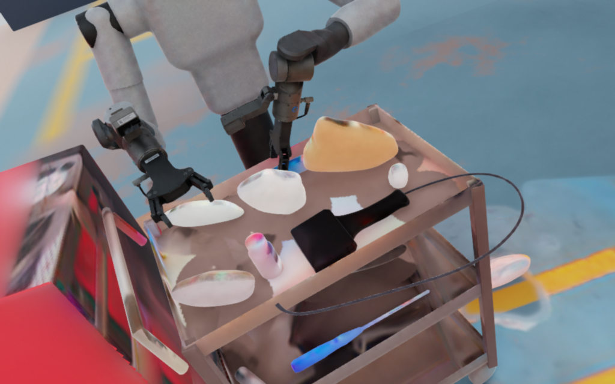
Q: Would you say the blue screwdriver near (x=304, y=363) or the thin dark cable near (x=329, y=308) is farther from the camera?
A: The blue screwdriver
Q: Would you say point (x=155, y=220) or point (x=66, y=156) is farther from the camera?
A: Point (x=66, y=156)
Q: Would you say point (x=415, y=152) or point (x=185, y=180) is farther from the camera?
A: Point (x=415, y=152)
Q: Would you say point (x=454, y=249) or point (x=71, y=263) is farther from the camera?
A: Point (x=454, y=249)
Q: In this picture, how far from the camera is point (x=283, y=341)?
A: Approx. 1271 millimetres
